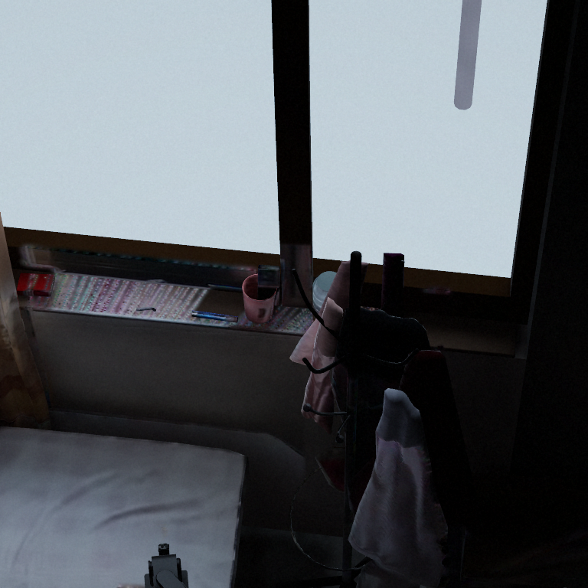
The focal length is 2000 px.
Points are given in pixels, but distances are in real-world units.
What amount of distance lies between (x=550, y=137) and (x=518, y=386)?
2.654 feet

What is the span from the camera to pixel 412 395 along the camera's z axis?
4426 mm

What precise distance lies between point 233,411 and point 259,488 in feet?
1.200

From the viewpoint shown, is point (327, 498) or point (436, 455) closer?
point (436, 455)

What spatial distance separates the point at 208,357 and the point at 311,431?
0.383m

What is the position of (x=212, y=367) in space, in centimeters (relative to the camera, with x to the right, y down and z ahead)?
(-20.3, 18.2, 498.6)

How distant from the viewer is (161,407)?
5.165 m

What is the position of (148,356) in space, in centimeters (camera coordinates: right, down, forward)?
(-36.1, 15.5, 498.7)

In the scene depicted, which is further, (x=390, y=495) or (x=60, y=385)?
(x=60, y=385)

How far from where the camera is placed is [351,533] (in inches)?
190.63

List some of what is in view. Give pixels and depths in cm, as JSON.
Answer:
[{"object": "pink cup", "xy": [250, 284], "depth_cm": 480.1}]

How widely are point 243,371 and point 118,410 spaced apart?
0.413 metres

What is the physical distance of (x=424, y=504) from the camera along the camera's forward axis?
15.079 feet

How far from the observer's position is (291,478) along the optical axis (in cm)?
535.3

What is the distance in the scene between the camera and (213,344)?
4909mm

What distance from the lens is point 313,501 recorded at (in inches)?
213.97

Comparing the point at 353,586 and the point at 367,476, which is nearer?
the point at 367,476

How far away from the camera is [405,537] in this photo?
186.51 inches
